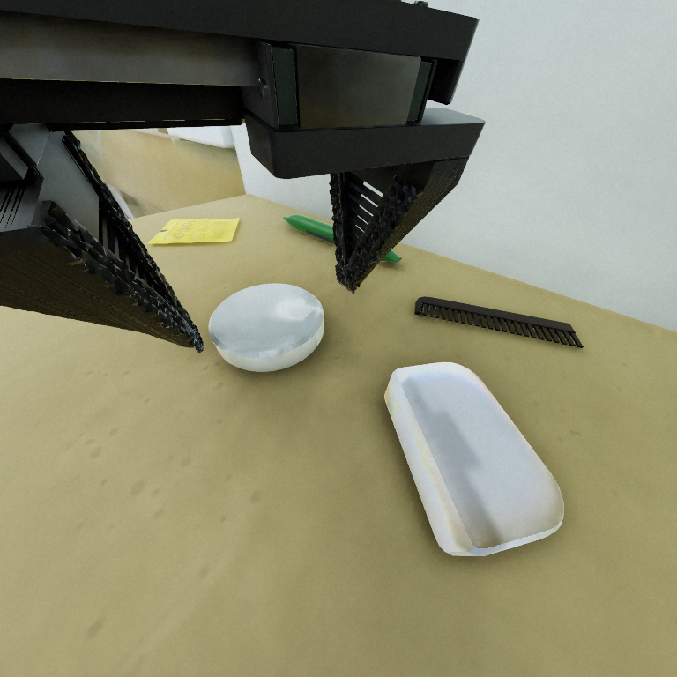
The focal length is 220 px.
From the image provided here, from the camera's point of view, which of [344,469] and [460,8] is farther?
[460,8]

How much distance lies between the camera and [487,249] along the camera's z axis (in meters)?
0.19

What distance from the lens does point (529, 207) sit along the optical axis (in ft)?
0.54

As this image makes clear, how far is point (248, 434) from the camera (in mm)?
96

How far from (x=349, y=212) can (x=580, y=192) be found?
156 millimetres

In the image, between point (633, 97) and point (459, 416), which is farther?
point (633, 97)

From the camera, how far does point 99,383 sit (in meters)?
0.11

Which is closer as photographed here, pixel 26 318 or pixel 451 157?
pixel 451 157

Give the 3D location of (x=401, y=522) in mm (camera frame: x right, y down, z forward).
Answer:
(22, 63, 77)

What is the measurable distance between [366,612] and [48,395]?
159 mm

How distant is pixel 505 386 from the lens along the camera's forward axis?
0.12 meters

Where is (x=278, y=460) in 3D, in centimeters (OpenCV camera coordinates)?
(-2.4, 4.9, 8.9)

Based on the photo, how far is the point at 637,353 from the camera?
0.14 m

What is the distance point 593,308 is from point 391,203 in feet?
0.63

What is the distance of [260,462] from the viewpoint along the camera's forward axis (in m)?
0.09

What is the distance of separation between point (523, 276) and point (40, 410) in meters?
0.31

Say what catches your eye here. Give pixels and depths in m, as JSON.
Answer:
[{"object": "green stick", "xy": [323, 229], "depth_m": 0.223}, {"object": "black comb", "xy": [558, 328], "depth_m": 0.144}, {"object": "yellow packet", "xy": [198, 229], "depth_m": 0.235}, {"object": "white rounded case", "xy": [452, 440], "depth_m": 0.072}, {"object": "white round tin", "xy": [280, 322], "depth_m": 0.122}]

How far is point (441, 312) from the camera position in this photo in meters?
0.16
